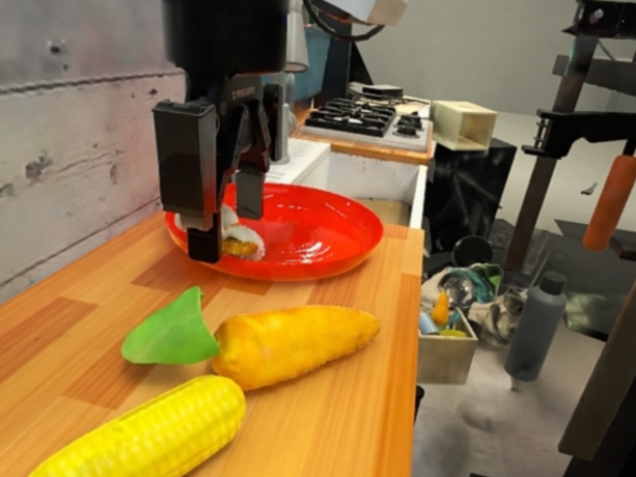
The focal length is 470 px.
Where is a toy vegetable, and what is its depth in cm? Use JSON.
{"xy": [258, 351], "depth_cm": 22.1}
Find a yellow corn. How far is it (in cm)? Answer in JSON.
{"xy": [91, 474], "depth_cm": 15.7}
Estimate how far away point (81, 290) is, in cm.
30.7
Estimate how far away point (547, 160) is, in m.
0.465
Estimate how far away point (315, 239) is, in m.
0.410
